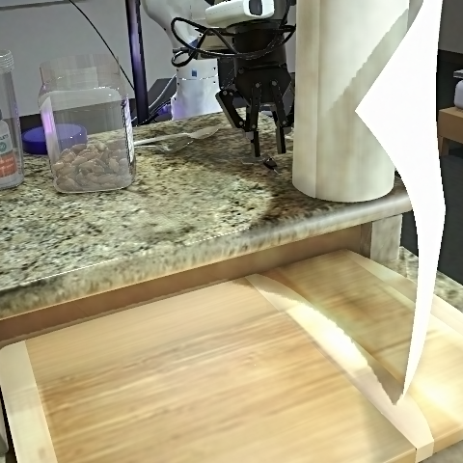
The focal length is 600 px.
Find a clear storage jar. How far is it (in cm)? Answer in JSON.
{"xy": [87, 106], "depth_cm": 77.3}
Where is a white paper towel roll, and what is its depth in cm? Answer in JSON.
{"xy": [344, 44], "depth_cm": 66.6}
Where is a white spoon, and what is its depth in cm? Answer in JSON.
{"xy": [199, 134], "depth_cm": 103.2}
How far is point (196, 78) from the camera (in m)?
1.520
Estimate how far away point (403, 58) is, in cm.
56.5
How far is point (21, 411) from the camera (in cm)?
57.4
